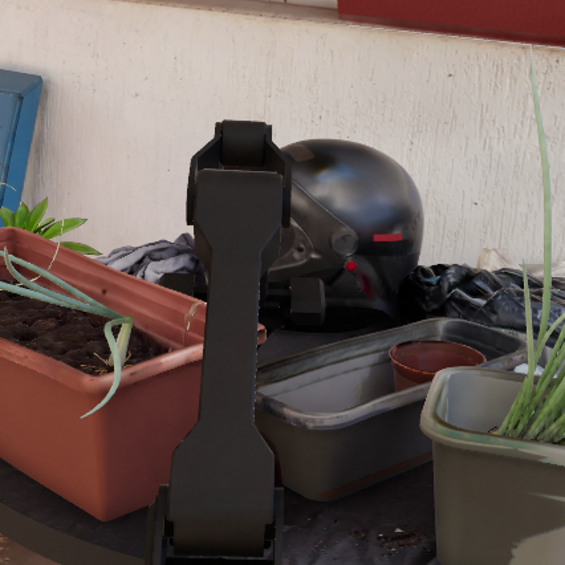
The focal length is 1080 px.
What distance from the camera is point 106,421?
0.898 metres

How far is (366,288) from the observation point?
55.26 inches

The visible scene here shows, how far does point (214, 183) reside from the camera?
2.787ft

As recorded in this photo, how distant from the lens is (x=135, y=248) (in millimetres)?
1545

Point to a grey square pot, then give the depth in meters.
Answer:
(494, 535), 0.861 meters

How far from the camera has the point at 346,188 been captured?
4.532ft

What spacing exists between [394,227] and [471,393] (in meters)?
0.464

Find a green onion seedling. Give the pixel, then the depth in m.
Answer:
[116,365], 0.781 m

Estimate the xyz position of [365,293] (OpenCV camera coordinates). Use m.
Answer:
(0.109, 0.015, 1.406)

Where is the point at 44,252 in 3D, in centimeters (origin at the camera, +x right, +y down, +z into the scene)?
(-26.7, -3.3, 122.8)

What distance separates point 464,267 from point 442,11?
52.6 centimetres

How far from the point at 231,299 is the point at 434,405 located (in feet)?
0.659

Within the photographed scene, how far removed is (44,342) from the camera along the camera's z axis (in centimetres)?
109.6

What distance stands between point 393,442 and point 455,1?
35.93 inches

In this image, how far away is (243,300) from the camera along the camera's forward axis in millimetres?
800

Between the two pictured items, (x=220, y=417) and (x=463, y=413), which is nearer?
(x=220, y=417)

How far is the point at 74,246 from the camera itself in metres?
1.346
